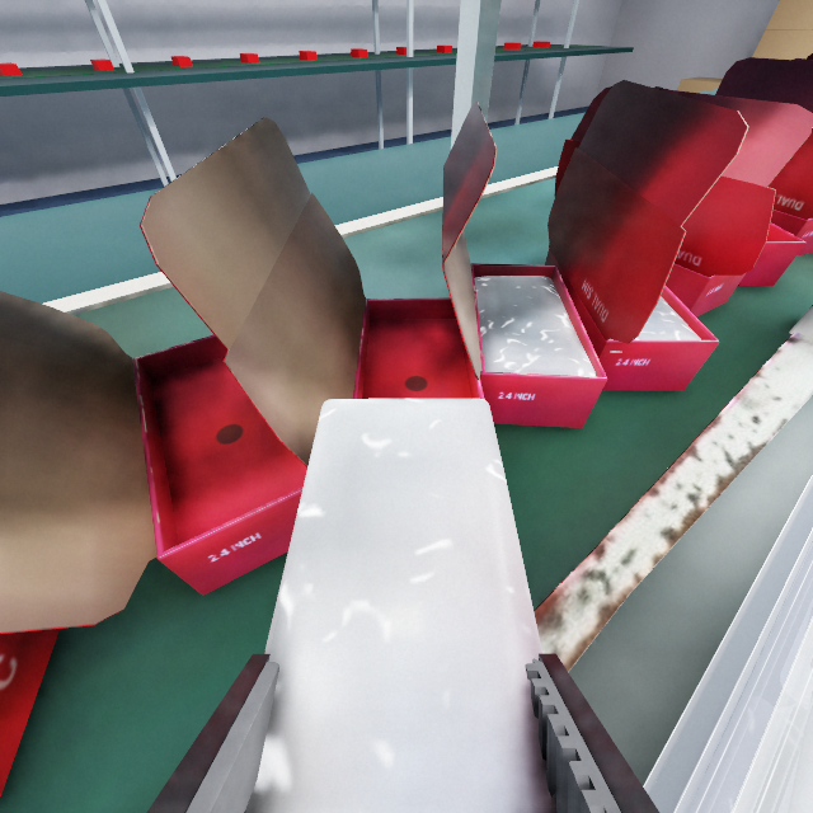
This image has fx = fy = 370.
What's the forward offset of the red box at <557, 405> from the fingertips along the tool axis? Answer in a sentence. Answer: Ignoring sideways offset, the red box at <557, 405> is ahead of the fingertips along the gripper's axis by 0.146 m.
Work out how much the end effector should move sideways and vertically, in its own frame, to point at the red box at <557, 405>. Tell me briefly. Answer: You'd move 0.090 m to the right and 0.056 m up.
